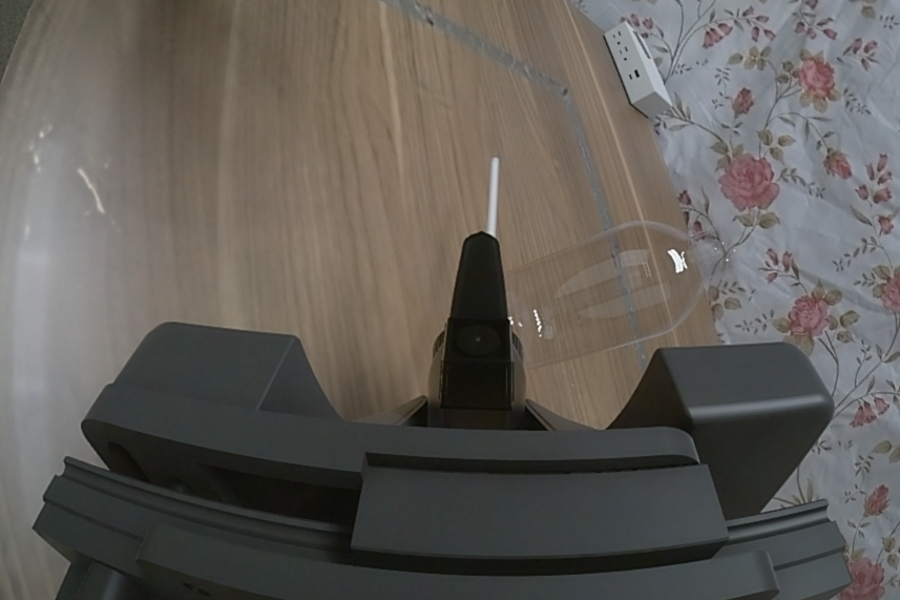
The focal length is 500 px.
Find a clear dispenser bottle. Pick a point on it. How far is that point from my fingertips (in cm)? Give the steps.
Where the fingertips would meet: at (472, 407), depth ≈ 15.6 cm
Clear dispenser bottle: at (615, 287), depth ≈ 22.6 cm
Forward = object depth − fingertip depth = 22.6 − 15.6 = 7.0 cm
Right of the fingertips ≈ 6.7 cm
Down from the fingertips ≈ -3.1 cm
Distance = √(forward² + right² + down²) = √(7.0² + 6.7² + (-3.1)²) = 10.2 cm
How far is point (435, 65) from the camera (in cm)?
34.6
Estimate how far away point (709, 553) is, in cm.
3.1
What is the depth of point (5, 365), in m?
0.11
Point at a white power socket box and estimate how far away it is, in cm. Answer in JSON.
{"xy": [653, 94], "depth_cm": 64.9}
